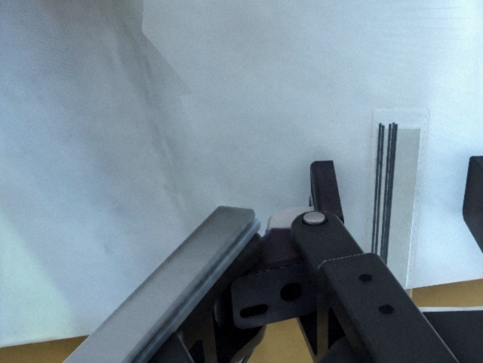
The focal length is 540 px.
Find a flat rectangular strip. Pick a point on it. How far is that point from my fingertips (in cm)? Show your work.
Where the fingertips would meet: at (399, 183), depth ~ 16.9 cm
Flat rectangular strip: at (396, 215), depth ~ 16.9 cm
Forward = object depth - fingertip depth = 16.9 - 16.9 = 0.0 cm
Right of the fingertips ~ -0.1 cm
Down from the fingertips ~ 1.0 cm
Total distance = sqrt(forward**2 + right**2 + down**2) = sqrt(0.0**2 + (-0.1)**2 + 1.0**2) = 1.0 cm
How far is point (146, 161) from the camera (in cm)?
16.8
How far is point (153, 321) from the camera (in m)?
0.086
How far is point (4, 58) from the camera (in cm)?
15.5
